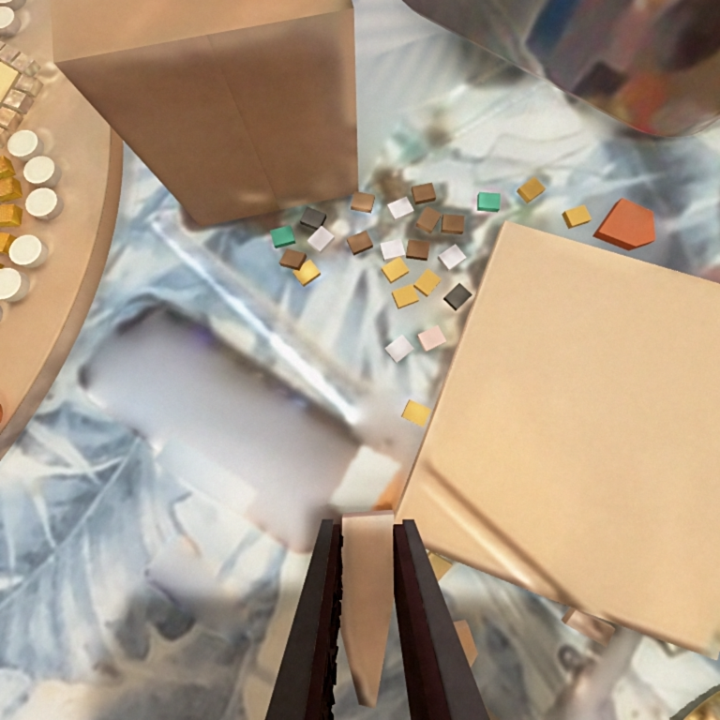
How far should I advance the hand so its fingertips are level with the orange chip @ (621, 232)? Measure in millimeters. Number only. 64
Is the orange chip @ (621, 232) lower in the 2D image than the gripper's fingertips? no
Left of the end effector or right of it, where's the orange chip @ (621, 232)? right
